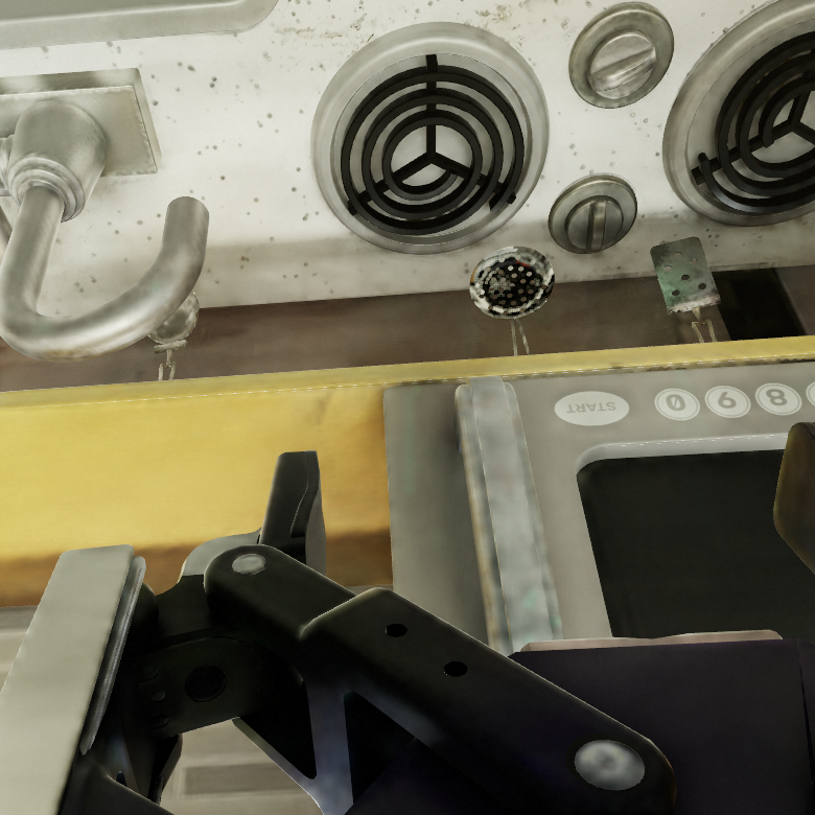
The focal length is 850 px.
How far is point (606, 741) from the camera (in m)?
0.07
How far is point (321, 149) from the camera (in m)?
0.47
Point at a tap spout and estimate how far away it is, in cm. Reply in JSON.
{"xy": [188, 228], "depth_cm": 36.2}
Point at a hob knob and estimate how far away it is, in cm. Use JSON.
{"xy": [599, 212], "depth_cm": 50.3}
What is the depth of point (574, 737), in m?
0.08
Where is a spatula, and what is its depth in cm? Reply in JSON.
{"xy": [692, 302], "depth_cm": 45.8}
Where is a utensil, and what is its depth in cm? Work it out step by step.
Pixel: (494, 265)
Endpoints: (469, 283), (540, 308)
Apparent size = √((540 − 469)² + (308 − 283)²) = 75 px
Real size ≈ 4.3 cm
Depth = focal length × real size ÷ apparent size = 850 × 4.3 ÷ 75 = 48.7 cm
